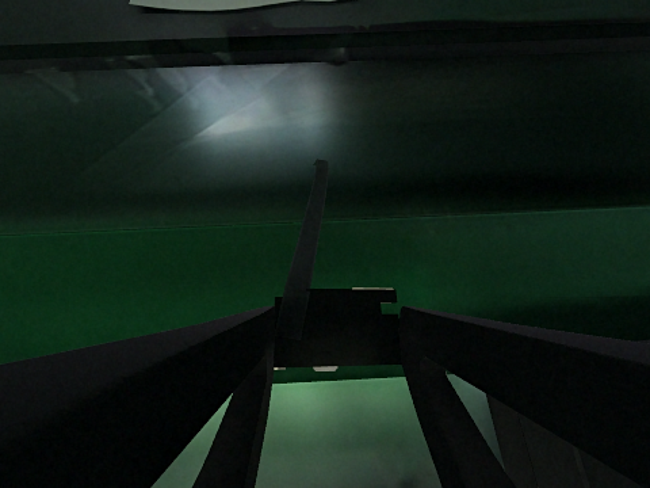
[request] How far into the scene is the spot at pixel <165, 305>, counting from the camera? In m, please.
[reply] 0.171 m
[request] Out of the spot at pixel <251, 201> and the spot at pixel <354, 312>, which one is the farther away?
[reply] The spot at pixel <251, 201>
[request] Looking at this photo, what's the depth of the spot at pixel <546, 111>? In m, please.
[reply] 0.240 m
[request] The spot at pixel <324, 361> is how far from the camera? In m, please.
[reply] 0.068 m
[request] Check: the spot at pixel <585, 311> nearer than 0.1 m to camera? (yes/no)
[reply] No
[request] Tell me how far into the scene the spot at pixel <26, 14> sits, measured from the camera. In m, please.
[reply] 0.262 m
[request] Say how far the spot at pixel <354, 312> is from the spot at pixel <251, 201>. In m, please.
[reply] 0.153 m
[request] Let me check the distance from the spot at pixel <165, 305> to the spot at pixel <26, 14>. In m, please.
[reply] 0.386 m
